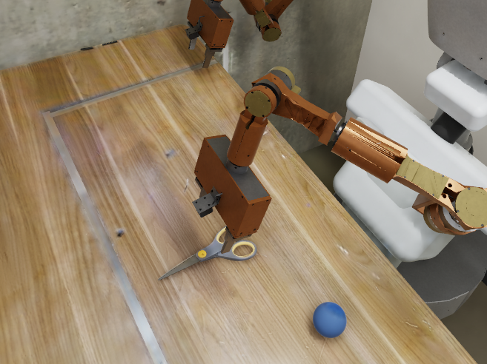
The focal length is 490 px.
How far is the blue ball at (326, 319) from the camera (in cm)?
82.1
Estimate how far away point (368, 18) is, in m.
2.014
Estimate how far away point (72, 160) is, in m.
1.119
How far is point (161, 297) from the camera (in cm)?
89.1
